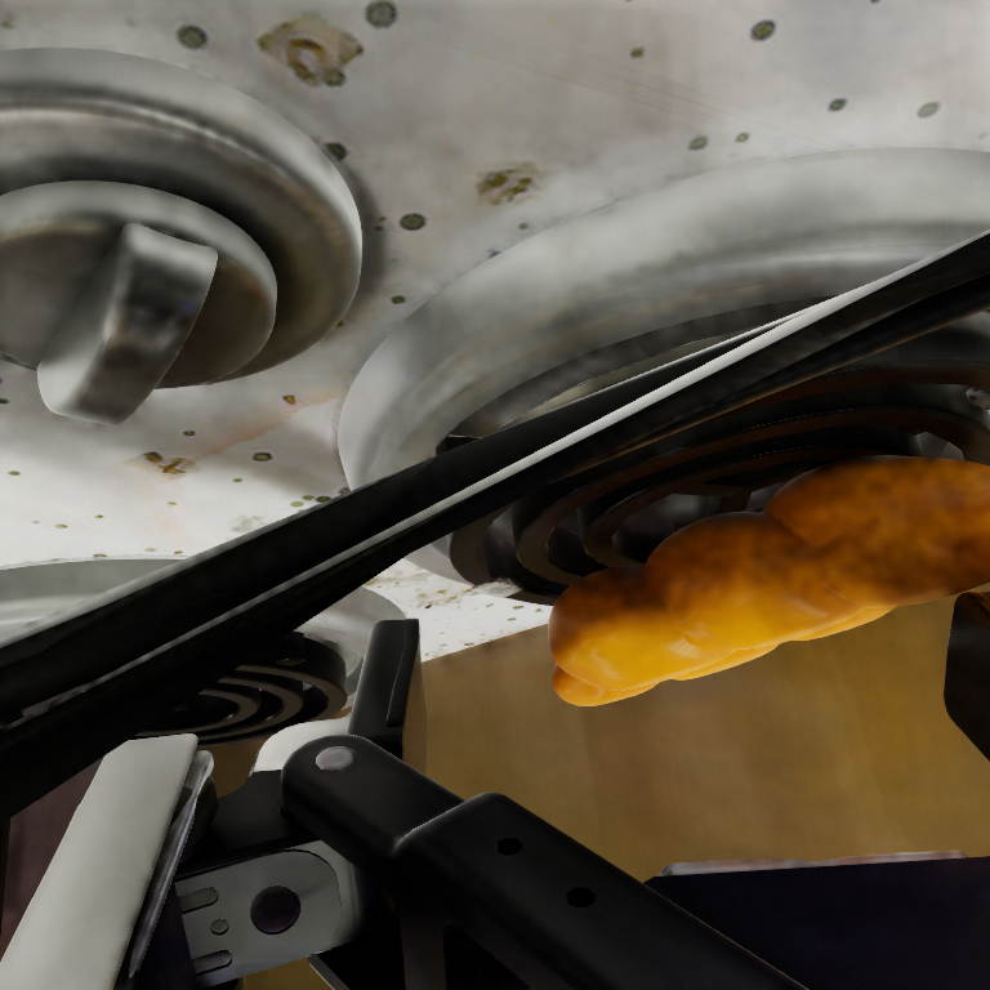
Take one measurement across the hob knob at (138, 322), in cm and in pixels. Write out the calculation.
Real span: about 2.3 cm
Endpoints: (138, 185), (138, 407)
Span in the image = 407 - 185 = 222 px
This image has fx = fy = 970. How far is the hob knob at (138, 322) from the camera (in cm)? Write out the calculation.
Distance = focal length * real span / span in the image = 970 * 2.3 / 222 = 10.0 cm
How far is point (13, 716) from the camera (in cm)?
25.2
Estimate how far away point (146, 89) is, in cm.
8.9
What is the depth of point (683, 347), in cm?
12.5
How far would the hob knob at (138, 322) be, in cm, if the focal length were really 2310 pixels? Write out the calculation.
Distance = focal length * real span / span in the image = 2310 * 2.3 / 222 = 23.9 cm
